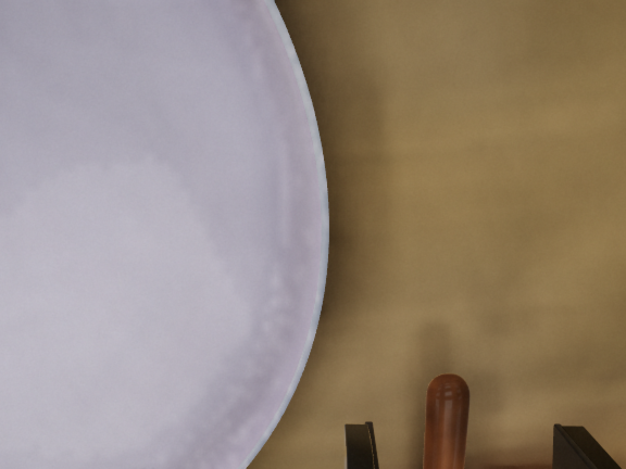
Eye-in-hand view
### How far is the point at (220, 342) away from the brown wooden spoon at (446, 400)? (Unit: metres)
about 0.068 meters

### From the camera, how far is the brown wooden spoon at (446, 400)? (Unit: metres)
about 0.179 meters

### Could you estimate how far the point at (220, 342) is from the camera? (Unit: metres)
about 0.195 meters

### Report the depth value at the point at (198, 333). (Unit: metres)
about 0.194 meters

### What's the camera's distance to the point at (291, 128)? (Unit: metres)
about 0.170 meters

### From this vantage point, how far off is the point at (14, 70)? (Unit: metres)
about 0.170 meters

